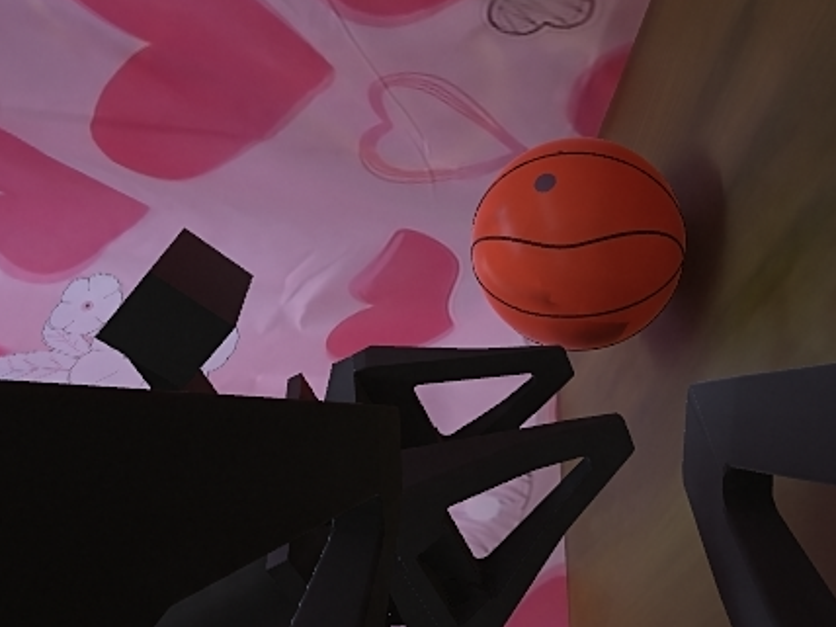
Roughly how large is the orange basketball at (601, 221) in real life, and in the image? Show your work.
Real size ≈ 12.0 cm
Edge pixels: (503, 320), (655, 168)
Size in pixels = √((655 − 503)² + (320 − 168)²) = 215 px
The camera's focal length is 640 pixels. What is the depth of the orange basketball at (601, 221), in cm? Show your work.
Distance = focal length × real size / size in pixels = 640 × 12.0 / 215 = 35.7 cm
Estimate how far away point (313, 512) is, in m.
0.05
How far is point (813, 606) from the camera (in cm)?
6.3
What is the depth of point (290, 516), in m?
0.04
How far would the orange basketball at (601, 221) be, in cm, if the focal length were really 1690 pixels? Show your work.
Distance = focal length × real size / size in pixels = 1690 × 12.0 / 215 = 94.3 cm
